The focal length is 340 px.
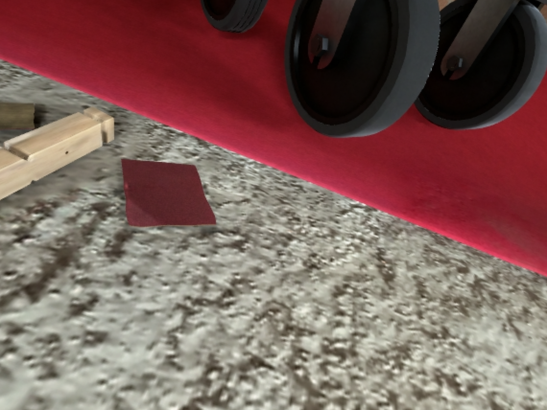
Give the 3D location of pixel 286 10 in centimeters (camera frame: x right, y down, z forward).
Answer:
(3.6, -54.1, 93.8)

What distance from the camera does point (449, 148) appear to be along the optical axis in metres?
0.546

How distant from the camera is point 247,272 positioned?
0.260 metres

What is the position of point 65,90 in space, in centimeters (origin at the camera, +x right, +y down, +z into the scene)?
(-22.3, -12.3, 36.8)

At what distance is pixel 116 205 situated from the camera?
0.894 feet

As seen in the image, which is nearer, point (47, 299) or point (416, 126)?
point (47, 299)

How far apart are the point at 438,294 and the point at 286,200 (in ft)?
0.534

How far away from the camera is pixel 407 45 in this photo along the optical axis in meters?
0.285

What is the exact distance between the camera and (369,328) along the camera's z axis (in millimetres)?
255

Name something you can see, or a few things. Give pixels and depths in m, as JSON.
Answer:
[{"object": "dark red square", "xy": [176, 192], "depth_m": 0.299}]

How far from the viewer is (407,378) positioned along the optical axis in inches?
9.16

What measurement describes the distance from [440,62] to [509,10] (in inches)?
4.24

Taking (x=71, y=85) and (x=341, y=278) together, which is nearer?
(x=341, y=278)

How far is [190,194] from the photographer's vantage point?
302mm

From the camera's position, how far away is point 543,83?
4.262ft

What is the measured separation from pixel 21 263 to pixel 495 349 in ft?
1.162

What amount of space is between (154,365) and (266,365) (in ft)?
0.217

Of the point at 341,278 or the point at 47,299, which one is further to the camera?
the point at 341,278
